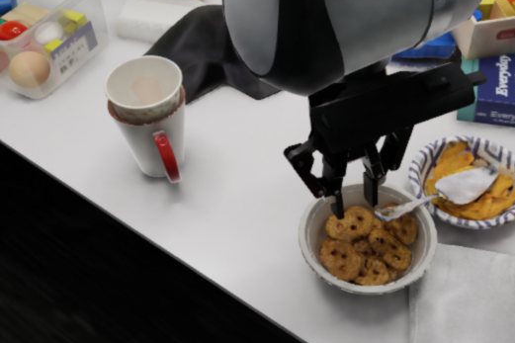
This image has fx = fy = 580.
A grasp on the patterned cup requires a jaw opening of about 0.087 m.
